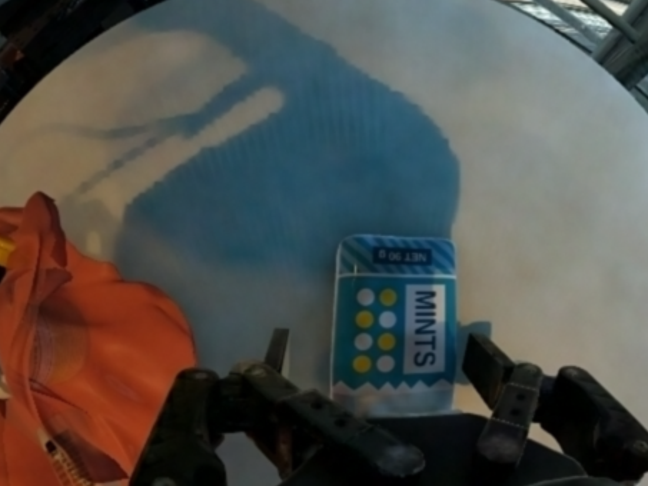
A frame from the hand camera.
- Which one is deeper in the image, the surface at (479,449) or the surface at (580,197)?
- The surface at (580,197).
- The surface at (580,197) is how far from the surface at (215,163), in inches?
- Around 10.3 inches.
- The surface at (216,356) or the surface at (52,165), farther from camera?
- The surface at (52,165).
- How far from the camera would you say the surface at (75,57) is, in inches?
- Around 9.6 inches.
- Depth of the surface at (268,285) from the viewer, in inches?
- Around 7.7 inches.
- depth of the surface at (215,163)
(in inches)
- Around 8.4 inches.
